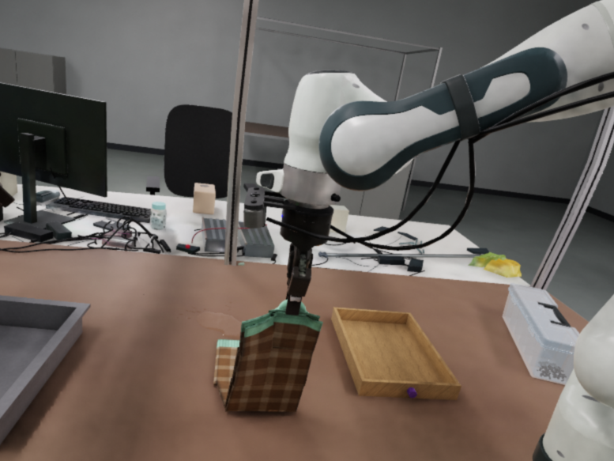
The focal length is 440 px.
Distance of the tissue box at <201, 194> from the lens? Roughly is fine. 2.0 m
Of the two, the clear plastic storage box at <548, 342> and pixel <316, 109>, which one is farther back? The clear plastic storage box at <548, 342>
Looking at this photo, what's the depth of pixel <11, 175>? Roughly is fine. 1.8 m
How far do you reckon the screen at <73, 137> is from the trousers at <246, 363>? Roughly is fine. 1.2 m
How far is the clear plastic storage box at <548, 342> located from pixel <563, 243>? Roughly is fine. 0.7 m
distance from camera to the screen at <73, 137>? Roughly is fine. 1.6 m
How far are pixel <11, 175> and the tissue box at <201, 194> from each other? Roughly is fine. 0.8 m
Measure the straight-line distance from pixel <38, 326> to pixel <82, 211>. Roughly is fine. 0.9 m
